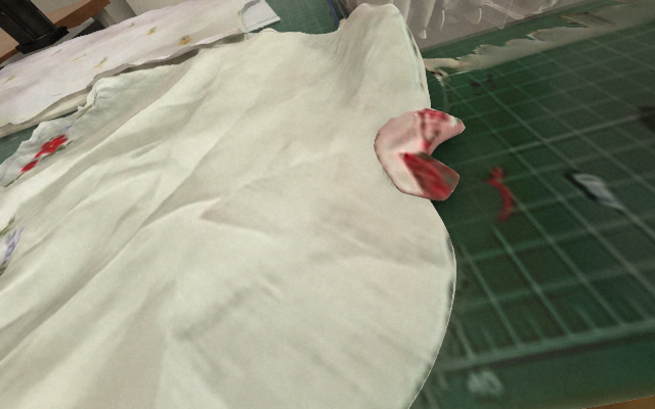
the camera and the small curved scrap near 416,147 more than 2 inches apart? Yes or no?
yes
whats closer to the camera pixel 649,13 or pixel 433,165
pixel 433,165
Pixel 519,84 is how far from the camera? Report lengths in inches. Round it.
4
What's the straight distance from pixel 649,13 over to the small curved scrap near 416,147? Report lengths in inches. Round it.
5
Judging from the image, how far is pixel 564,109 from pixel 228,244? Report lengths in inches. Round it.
5
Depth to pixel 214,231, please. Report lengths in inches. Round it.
3
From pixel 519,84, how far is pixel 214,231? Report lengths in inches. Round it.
5
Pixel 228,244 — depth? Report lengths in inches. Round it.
3
